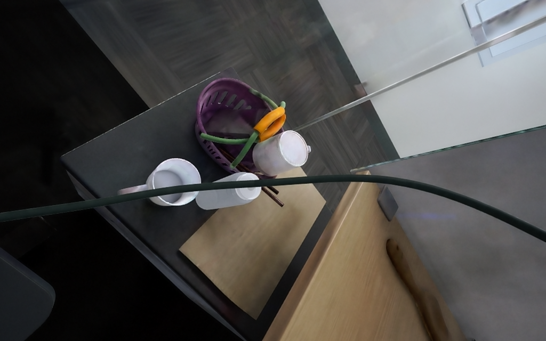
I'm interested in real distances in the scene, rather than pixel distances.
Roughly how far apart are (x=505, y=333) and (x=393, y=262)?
1.338 feet

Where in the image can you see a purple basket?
[245, 94]

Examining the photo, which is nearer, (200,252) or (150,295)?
(200,252)

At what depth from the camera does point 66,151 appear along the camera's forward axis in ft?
2.543

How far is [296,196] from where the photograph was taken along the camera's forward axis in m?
0.617

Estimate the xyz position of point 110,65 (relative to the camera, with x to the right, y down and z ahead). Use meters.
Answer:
(-0.627, -0.405, 0.898)

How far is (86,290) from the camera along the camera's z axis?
0.747 meters

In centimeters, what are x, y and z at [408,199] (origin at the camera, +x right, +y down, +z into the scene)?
(26.5, 5.7, 45.6)

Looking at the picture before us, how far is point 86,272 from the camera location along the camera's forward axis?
75.4 centimetres

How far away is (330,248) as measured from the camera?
343mm

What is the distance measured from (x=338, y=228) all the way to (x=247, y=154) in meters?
0.232

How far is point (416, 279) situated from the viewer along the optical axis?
492 millimetres

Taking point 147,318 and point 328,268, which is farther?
point 147,318

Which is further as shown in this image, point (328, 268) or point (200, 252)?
point (200, 252)

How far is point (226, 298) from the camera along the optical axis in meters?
0.456

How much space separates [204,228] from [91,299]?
621mm

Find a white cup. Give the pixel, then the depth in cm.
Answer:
[290, 154], 40.8 cm

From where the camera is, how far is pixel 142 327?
0.821m

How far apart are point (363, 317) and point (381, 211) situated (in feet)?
0.613
